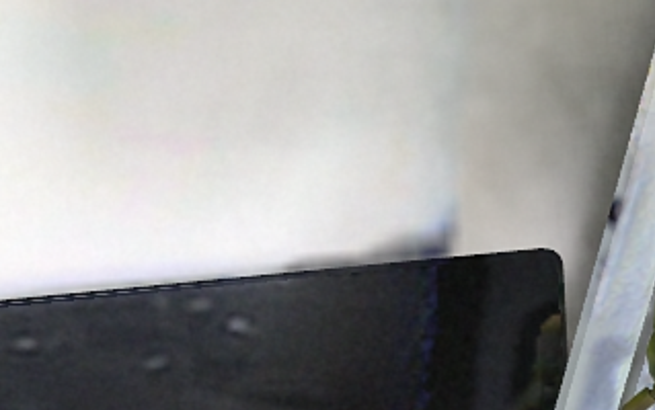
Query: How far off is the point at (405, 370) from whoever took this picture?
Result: About 0.344 m.
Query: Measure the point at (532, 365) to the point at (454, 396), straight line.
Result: About 0.016 m.
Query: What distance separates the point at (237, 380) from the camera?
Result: About 0.345 m.
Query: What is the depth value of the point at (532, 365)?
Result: About 0.344 m.
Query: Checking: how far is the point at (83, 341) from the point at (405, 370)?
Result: About 0.061 m.
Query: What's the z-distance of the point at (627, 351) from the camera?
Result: About 0.312 m.
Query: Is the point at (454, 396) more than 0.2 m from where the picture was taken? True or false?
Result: True.
